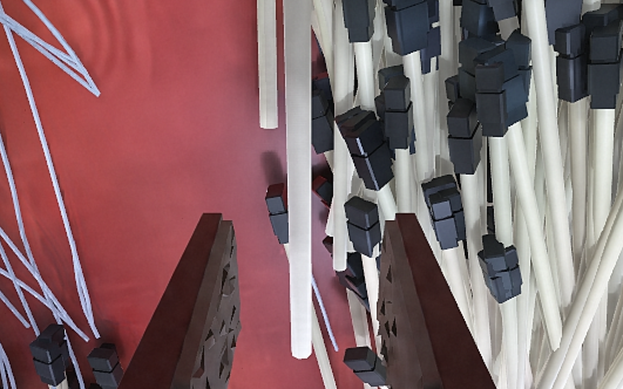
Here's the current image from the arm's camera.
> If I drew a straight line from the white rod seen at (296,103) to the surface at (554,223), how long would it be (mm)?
110 mm
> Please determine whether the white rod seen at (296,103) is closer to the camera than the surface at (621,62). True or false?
true
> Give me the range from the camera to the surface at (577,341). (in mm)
193 mm
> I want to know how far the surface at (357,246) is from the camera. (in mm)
201 mm
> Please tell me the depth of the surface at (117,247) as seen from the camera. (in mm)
233 mm
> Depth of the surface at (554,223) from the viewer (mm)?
175 mm
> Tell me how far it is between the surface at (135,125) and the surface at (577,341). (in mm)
178 mm
